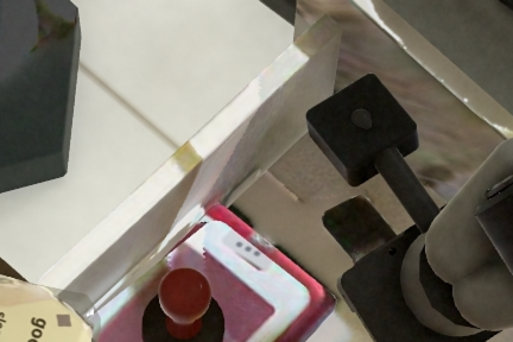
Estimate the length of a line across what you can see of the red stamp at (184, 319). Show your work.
True size ~ 4.3 cm
Edges: (142, 319), (224, 319)
Size in pixels = 224 - 142 = 82 px
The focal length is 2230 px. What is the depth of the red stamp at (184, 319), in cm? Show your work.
Depth = focal length * true size / size in pixels = 2230 * 4.3 / 82 = 116.9 cm
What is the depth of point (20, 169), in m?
1.53
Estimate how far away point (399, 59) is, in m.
1.16
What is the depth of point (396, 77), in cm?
118.3
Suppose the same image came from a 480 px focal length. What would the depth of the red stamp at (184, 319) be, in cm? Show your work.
Depth = focal length * true size / size in pixels = 480 * 4.3 / 82 = 25.2 cm
